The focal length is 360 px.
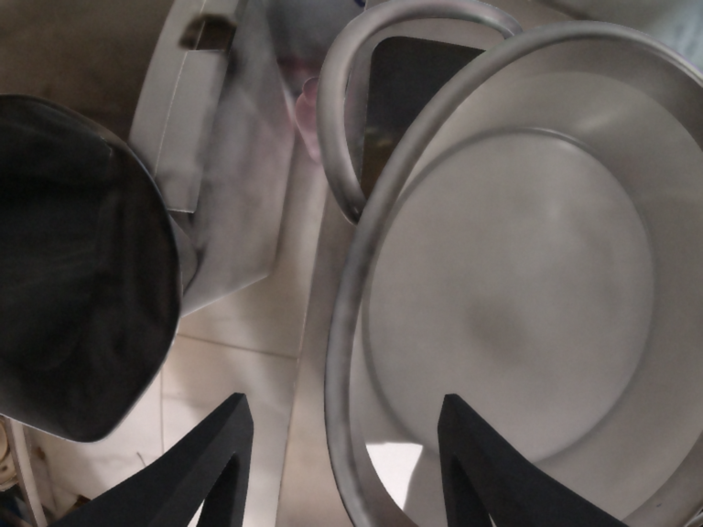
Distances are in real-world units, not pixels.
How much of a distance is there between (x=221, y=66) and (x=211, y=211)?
15.2 cm

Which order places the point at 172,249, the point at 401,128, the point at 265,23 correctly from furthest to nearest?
the point at 265,23 > the point at 401,128 > the point at 172,249

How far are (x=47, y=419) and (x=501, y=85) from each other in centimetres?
28.0

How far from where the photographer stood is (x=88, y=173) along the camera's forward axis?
0.428 meters

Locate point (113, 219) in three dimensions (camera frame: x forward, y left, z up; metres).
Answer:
(0.134, 0.103, 0.019)

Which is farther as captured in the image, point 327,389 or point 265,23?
point 265,23

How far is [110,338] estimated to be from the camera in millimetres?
135

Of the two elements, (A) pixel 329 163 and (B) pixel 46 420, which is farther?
(B) pixel 46 420

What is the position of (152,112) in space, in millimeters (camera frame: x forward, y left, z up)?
(137, 89, 67)

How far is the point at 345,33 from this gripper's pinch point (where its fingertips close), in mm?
108

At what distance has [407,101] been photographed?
0.222 m

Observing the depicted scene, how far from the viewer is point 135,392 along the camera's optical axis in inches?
5.49

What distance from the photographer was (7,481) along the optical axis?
1.484ft

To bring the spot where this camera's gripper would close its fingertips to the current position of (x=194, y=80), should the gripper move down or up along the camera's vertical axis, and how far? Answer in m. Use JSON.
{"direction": "up", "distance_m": 0.119}

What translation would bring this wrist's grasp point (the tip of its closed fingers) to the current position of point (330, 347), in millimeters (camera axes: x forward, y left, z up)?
(15, 4, 14)

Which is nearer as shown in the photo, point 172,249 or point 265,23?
point 172,249

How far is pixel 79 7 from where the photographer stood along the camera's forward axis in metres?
0.286

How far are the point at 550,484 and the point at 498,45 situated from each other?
122mm

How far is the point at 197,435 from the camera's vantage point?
0.061 m

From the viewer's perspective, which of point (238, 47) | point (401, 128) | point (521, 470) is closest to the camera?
point (521, 470)

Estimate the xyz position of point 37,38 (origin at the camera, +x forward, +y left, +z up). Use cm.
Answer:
(30.0, 43.2, 31.0)

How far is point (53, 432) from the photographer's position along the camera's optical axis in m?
0.145

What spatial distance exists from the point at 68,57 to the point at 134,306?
0.526 m

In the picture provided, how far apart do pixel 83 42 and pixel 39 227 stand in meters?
0.278

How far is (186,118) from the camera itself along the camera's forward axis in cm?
13.8

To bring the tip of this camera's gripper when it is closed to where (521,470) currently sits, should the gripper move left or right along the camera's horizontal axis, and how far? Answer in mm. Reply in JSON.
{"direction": "right", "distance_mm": 30}

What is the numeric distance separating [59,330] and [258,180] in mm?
293
